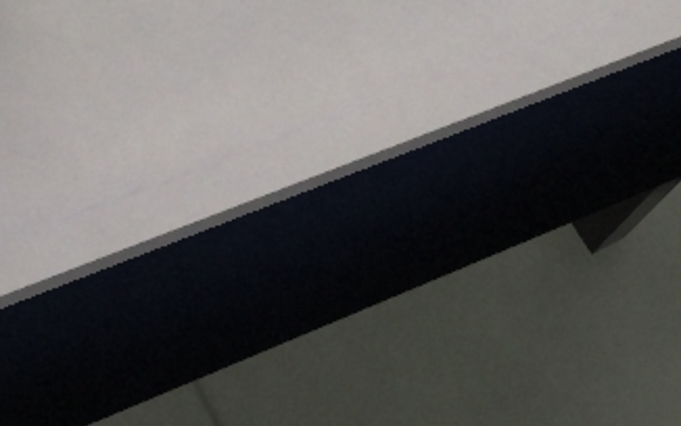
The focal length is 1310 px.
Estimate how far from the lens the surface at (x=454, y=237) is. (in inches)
approx. 15 inches

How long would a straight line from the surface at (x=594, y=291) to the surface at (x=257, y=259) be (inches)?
approx. 33 inches

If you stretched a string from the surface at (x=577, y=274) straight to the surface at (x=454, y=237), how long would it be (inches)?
approx. 29 inches

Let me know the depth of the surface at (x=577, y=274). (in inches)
approx. 43 inches

